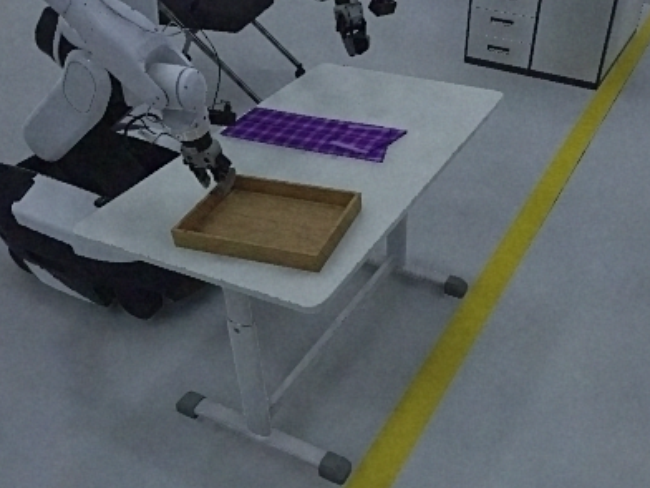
The box at pixel <242, 216> closer than 80 centimetres to the lens?
No
depth of point <403, 319>
Roughly is fine. Spell it out.
Two hundred four centimetres
Please tell me the depth of point <450, 387> as seen from the camera. Roughly is fine. Spell it out.
One hundred eighty centimetres
